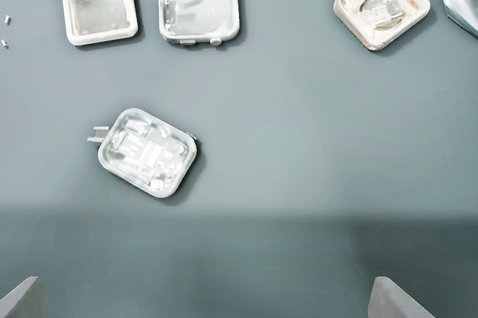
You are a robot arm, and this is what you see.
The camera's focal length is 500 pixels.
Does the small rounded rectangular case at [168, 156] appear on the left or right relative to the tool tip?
left
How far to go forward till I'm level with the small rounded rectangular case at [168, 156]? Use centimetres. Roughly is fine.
~12 centimetres
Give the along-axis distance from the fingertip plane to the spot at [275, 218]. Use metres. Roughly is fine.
~0.10 metres
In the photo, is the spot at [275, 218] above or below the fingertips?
above
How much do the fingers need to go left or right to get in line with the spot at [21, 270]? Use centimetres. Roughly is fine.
left 10 centimetres
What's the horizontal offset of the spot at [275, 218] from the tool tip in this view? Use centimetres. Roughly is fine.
right 3 centimetres
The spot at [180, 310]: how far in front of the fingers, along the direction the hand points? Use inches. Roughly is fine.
~3 inches
